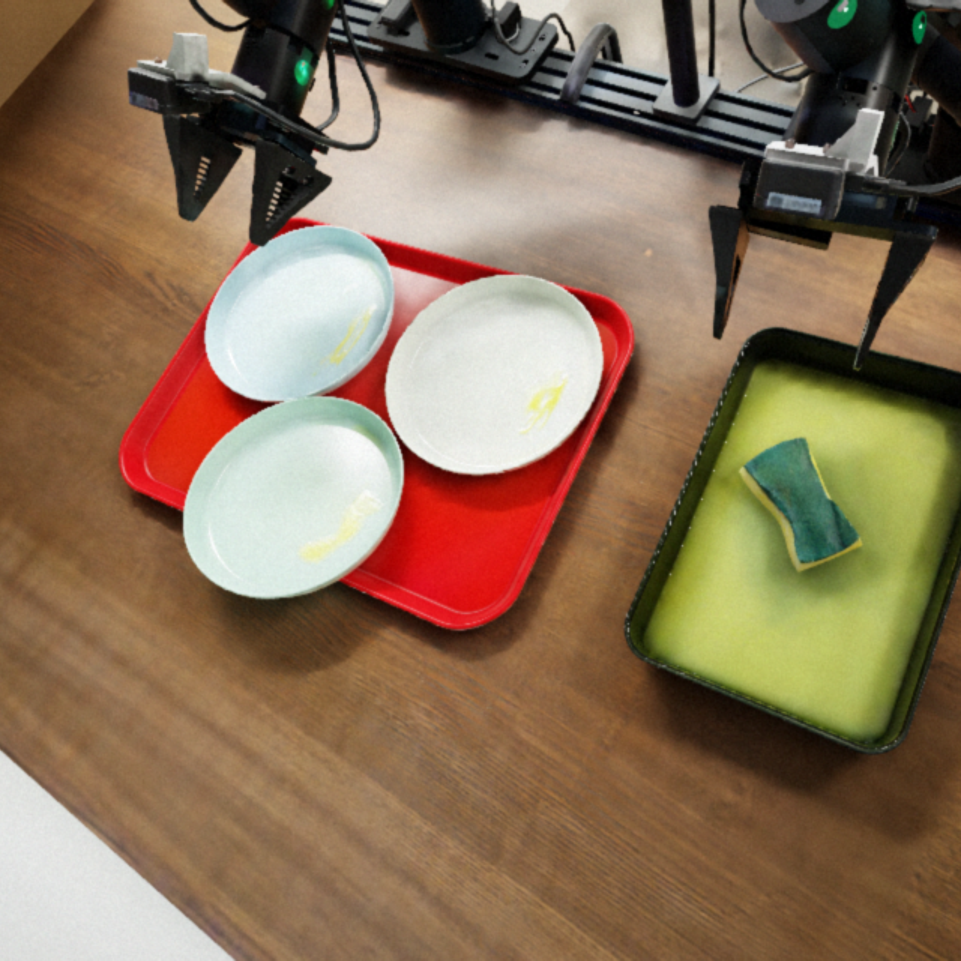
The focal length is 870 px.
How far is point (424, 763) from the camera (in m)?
0.622
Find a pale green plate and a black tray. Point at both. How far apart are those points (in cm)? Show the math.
Pale green plate: pixel (283, 469), depth: about 73.2 cm
Black tray: pixel (736, 572), depth: about 61.1 cm
Gap across the image: about 36.5 cm
Depth gap = 73.2 - 61.1 = 12.1 cm
Straight-line distance = sqrt(gap across the image^2 + depth gap^2) = sqrt(36.5^2 + 12.1^2) = 38.5 cm
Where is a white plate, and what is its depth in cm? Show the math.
Pixel: (452, 376)
Edges: (387, 374), (601, 374)
Span in the image = 601 - 387 = 214 px
Actual span: about 18.3 cm
Depth = focal length * actual span / span in the image = 870 * 18.3 / 214 = 74.4 cm
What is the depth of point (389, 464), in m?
0.716
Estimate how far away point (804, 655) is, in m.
0.579
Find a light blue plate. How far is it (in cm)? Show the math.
Pixel: (290, 332)
Edges: (209, 361), (391, 270)
Span in the image = sqrt((391 - 209)^2 + (361 - 270)^2) = 203 px
Actual span: about 18.5 cm
Depth = focal length * actual span / span in the image = 870 * 18.5 / 203 = 79.3 cm
